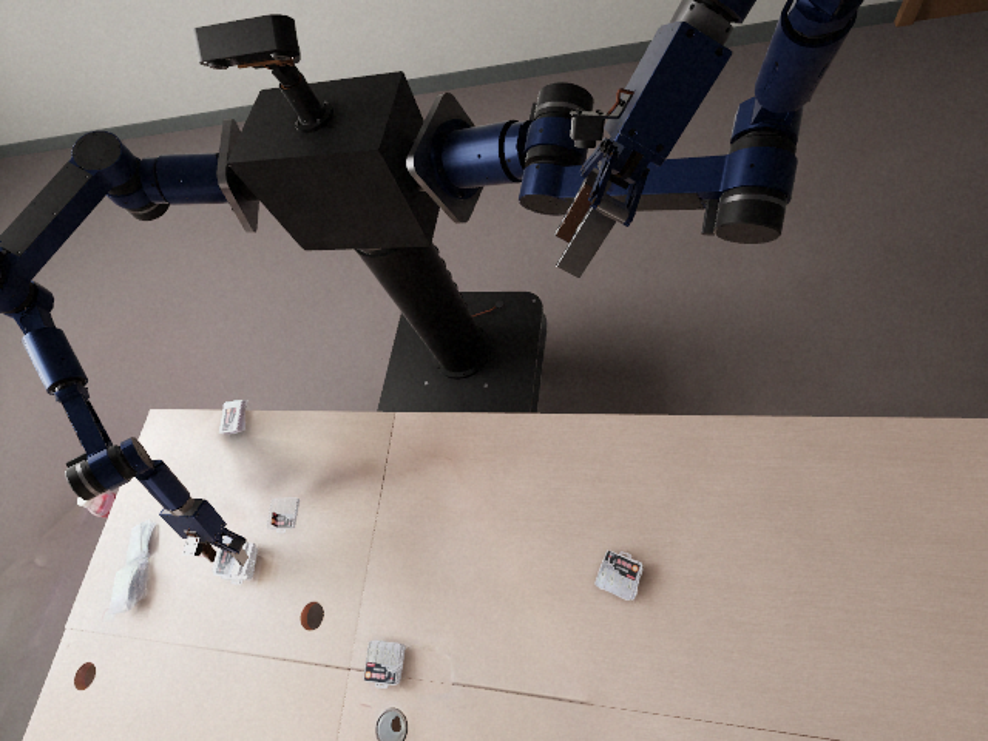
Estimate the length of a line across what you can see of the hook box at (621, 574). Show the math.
Physical span ~ 6.6 cm
Edges: (600, 567), (637, 580)
Apparent span = sqrt((637 - 600)**2 + (580 - 567)**2) = 39 px
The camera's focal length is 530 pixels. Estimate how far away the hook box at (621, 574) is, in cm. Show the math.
Depth = focal length * physical span / apparent span = 530 * 6.6 / 39 = 89.7 cm
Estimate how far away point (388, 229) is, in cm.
100.2
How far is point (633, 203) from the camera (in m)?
0.38
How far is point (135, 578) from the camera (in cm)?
115.3
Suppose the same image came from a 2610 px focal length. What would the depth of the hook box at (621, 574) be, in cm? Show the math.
Depth = focal length * physical span / apparent span = 2610 * 6.6 / 39 = 441.7 cm
